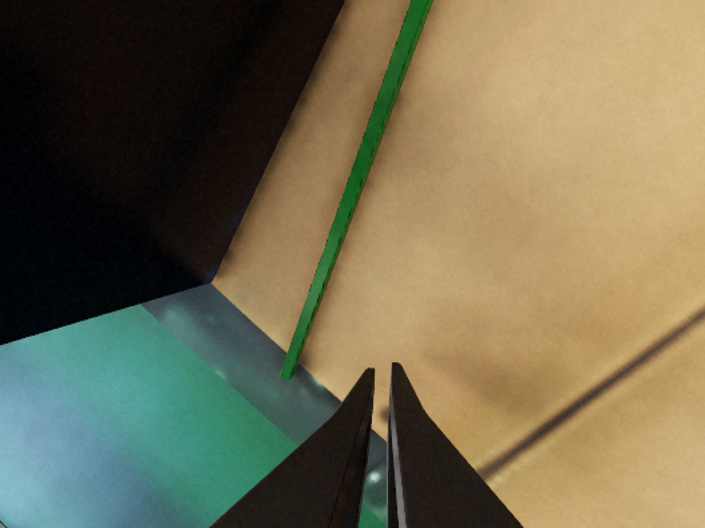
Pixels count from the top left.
need to line up on the green thin stick, how much each way
In centimetres, please.
Answer: Centering the claw on the green thin stick means moving it 0.6 cm to the right and 10.4 cm up.
How far above or below the gripper's pointing line does the spot at pixel x=190, y=516 sit in the in-hand camera, in centimetres?
Answer: Aligning the fingers with the spot at pixel x=190, y=516, as seen in the wrist camera, takes a vertical move of 16.7 cm down.
how much left or right till im lined up with the spot at pixel x=190, y=516
In centimetres, please.
Answer: The lateral move that lines the hand up with the spot at pixel x=190, y=516 is 14.2 cm to the left.
lateral delta fingertips to the spot at pixel x=298, y=337
In centimetres, please.
Answer: Measured left/right from the fingertips, the spot at pixel x=298, y=337 sits 4.0 cm to the left.
Forward gap along the gripper's pointing direction between gripper tips and the green thin stick, in centimetres?
Answer: Looking down the gripper's axis, the fingertips are behind the green thin stick by 3.4 cm.
What's the along-axis gap between the gripper tips and the spot at pixel x=190, y=516, in centimetres?
Answer: The approach depth from the fingertips to the spot at pixel x=190, y=516 is about 3.7 cm.
